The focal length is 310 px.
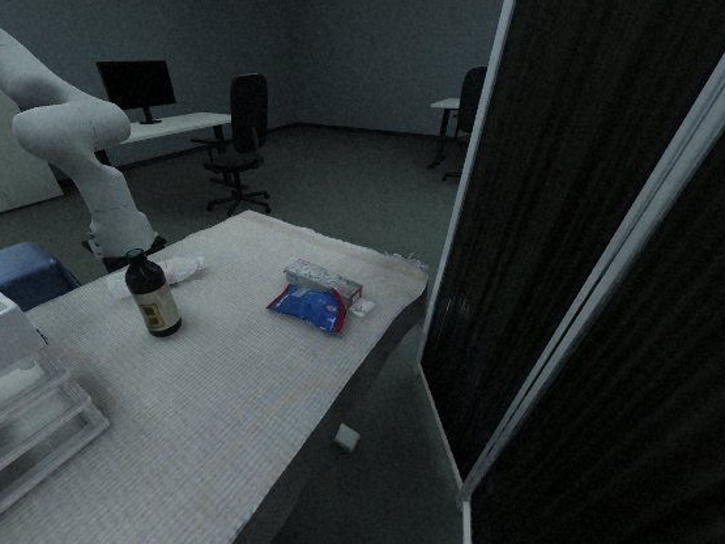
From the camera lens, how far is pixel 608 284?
1.655ft

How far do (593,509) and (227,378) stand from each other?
55.6cm

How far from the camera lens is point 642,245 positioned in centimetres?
46.0

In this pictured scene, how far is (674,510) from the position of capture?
1.118 feet

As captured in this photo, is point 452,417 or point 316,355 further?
point 452,417

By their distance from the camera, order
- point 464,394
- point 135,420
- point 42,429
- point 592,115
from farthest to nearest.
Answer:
point 464,394, point 592,115, point 135,420, point 42,429

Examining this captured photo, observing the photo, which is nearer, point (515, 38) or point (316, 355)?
point (316, 355)

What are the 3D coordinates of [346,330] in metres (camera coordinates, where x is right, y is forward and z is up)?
(-0.046, 0.637, -0.122)

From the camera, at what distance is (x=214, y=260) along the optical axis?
81.2cm

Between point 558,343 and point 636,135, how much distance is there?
1.106 ft

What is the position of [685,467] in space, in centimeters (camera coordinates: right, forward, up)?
(29.8, 34.3, -18.7)

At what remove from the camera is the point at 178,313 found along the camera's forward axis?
579 mm

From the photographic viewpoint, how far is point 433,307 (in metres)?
1.22

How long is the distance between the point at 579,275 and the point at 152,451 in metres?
0.73

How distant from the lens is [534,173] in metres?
0.67

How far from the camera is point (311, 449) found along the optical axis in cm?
47.5

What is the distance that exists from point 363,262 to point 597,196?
1.620ft
